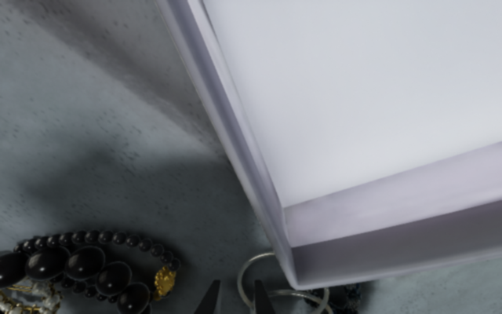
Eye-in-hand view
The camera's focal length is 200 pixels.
Prompt: Tool tip moves 2 centimeters along its heading. Still short of the surface at 376,310 afterwards?
Response: no

Prompt: What translation, sideways and vertical only, points the jaws at the surface at 478,312?
Response: right by 16.1 centimeters; down by 3.7 centimeters

Prompt: Is the target, the surface at 443,300, left or right of where the fingers are?
Response: right

Prompt: On which side, left or right, of the fingers is the surface at 376,310?
Response: right

